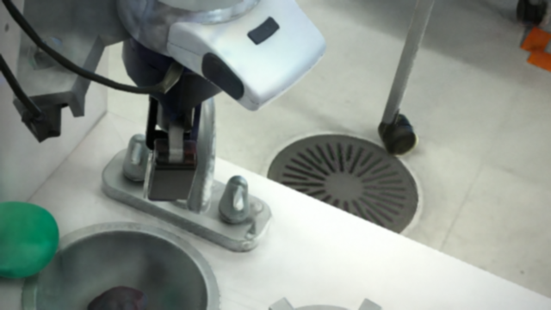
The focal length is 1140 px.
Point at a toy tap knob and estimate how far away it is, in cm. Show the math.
Position in the image: (238, 188)
Edges: (233, 175), (233, 223)
Apparent size = 223 - 175 = 48 px
Real size ≈ 4.4 cm
Distance = focal length × real size / apparent size = 1140 × 4.4 / 48 = 104.5 cm
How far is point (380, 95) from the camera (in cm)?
186.0
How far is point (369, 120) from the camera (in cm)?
181.3
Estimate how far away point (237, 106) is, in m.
1.797
